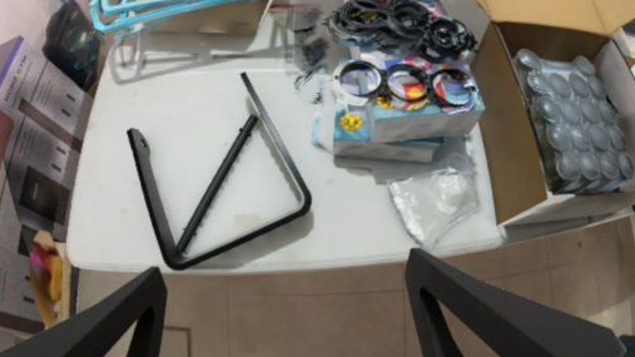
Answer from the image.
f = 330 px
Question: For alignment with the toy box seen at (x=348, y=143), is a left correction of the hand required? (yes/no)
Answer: no

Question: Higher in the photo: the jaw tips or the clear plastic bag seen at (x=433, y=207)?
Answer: In the photo, the clear plastic bag seen at (x=433, y=207) appears higher than the jaw tips.

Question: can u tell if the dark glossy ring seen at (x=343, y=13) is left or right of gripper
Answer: Right, no doubt.

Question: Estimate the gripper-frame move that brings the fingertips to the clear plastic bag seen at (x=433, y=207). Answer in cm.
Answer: The gripper should go 20.0 centimetres right, 13.9 centimetres down and 24.9 centimetres forward.

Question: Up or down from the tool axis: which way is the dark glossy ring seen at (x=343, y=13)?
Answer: It's up in the gripper's frame.

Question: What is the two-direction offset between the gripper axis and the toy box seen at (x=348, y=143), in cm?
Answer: You'd move 9.2 centimetres right and 7.6 centimetres down.

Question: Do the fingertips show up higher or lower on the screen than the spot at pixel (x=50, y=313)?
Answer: In the image, the fingertips appear higher than the spot at pixel (x=50, y=313).

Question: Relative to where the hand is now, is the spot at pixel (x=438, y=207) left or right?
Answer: I'm going with right.

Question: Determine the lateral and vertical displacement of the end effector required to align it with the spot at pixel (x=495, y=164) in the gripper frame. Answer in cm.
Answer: The in-plane displacement from the gripper axis to the spot at pixel (x=495, y=164) amounts to 30.1 centimetres right and 8.9 centimetres down.

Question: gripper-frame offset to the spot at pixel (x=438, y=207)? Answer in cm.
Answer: The fingertips will meet the spot at pixel (x=438, y=207) after a gripper-frame move of 20.8 centimetres right, 13.8 centimetres down and 24.8 centimetres forward.

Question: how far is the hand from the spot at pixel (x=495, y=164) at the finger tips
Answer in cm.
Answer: The gap is 41.5 centimetres.

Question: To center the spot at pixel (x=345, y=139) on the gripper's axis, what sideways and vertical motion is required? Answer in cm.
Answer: In the gripper's frame, pointing the fingers straight at the spot at pixel (x=345, y=139) calls for a shift of 8.5 centimetres right and 6.9 centimetres down.

